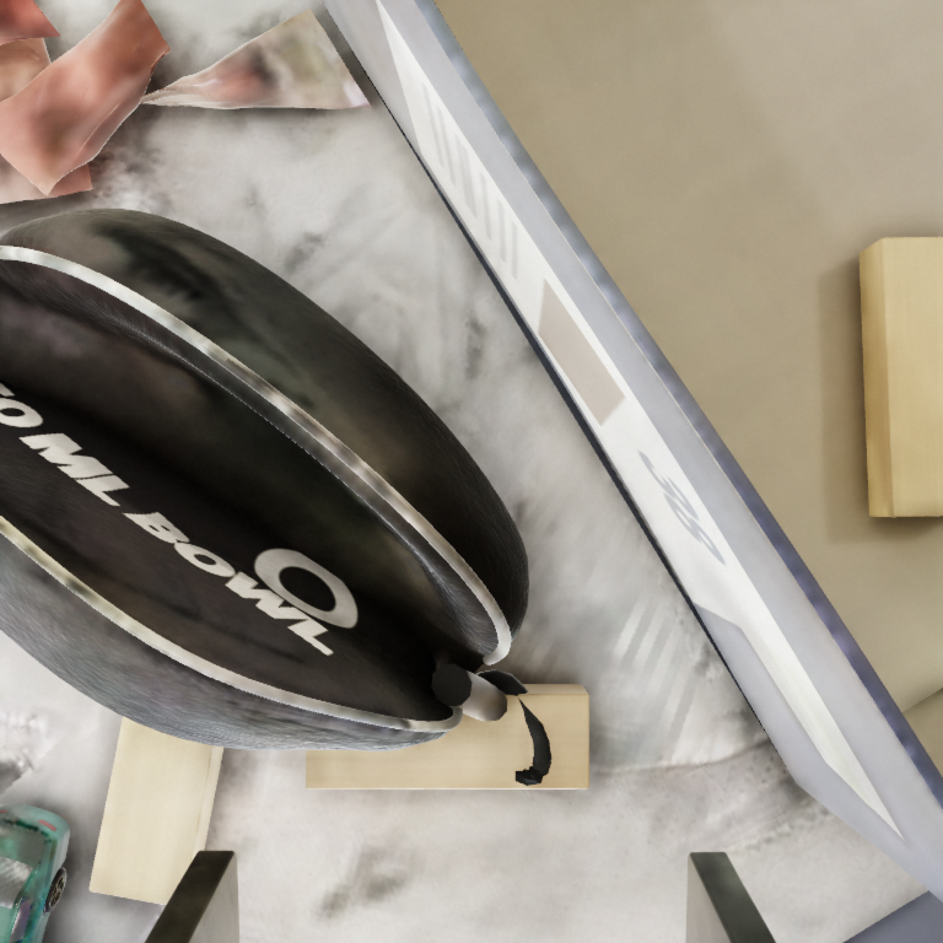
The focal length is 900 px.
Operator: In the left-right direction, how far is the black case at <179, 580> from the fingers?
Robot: Maybe 6.1 cm to the left.
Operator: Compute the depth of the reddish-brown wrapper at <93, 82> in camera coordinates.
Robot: That's 24.4 cm.
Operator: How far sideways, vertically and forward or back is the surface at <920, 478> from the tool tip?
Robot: 12.3 cm to the right, 7.4 cm up and 6.4 cm forward from the fingertips.
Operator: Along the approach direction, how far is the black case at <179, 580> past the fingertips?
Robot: That'd be 1.4 cm.
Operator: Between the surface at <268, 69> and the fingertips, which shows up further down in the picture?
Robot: The fingertips are further down in the picture.
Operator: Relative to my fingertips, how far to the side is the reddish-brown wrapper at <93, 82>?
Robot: It's 10.1 cm to the left.
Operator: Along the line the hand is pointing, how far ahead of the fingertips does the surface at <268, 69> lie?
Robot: It's 7.8 cm.
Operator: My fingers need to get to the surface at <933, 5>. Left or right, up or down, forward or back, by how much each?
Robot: 13.8 cm to the right, 21.0 cm up and 9.9 cm forward, relative to the hand.
